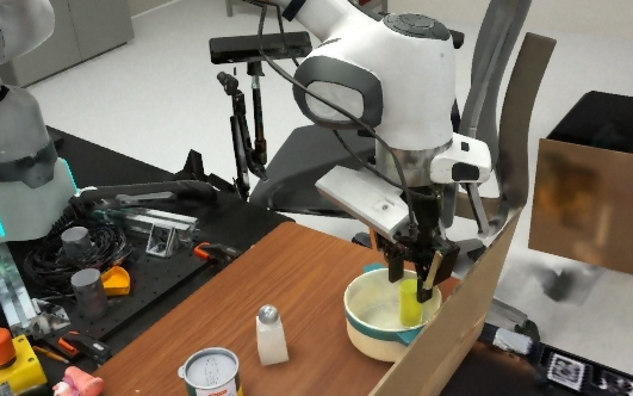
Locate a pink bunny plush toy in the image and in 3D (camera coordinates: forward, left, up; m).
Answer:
(73, 391), at (0.824, 0.291, -0.232)

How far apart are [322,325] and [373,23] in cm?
40.2

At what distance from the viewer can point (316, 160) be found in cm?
187.9

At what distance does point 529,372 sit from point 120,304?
605 millimetres

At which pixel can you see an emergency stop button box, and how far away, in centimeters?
[5,365], 88.7 centimeters

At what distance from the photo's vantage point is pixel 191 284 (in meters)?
1.109

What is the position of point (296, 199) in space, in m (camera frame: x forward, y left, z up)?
(1.712, 0.050, -0.004)

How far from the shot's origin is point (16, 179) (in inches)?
43.21

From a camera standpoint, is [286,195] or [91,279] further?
[286,195]

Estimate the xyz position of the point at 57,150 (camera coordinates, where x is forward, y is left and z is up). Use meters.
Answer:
(1.572, 0.590, 0.107)

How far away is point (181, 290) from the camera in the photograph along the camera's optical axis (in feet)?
3.601

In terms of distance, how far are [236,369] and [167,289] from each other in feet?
1.058

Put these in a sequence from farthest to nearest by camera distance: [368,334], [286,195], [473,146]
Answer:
[286,195] → [368,334] → [473,146]

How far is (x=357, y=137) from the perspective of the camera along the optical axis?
198.0 centimetres

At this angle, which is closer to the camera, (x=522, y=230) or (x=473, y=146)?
(x=473, y=146)

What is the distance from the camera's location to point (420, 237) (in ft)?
2.736

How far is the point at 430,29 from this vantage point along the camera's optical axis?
0.713 m

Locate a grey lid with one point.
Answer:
[199, 365]

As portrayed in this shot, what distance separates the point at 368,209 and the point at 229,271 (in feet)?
1.230

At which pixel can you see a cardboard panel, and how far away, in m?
[421,385], 0.791 m

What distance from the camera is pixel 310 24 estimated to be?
2.815 feet
